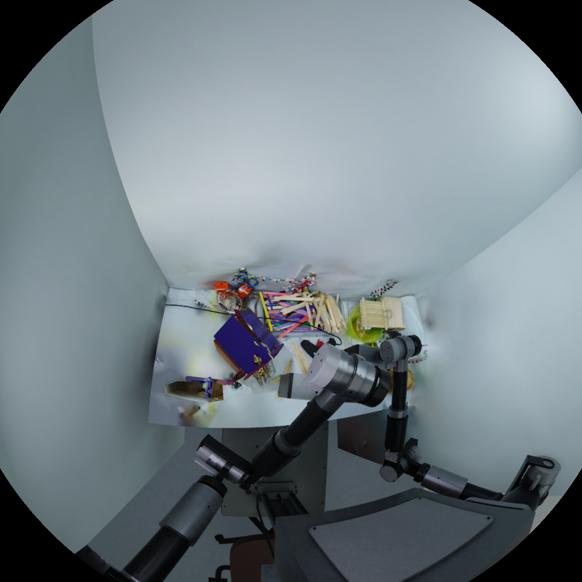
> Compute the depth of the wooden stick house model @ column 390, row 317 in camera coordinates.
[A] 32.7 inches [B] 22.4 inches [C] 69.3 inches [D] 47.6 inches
[A] 32.7 inches
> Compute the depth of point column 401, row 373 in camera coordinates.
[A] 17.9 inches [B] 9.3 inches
[A] 17.9 inches
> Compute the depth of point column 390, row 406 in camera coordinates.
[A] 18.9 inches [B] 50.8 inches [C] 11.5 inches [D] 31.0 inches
[A] 18.9 inches
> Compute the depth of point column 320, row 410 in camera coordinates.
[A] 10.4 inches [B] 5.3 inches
[A] 10.4 inches
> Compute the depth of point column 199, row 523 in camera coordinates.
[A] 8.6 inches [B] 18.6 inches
[A] 8.6 inches
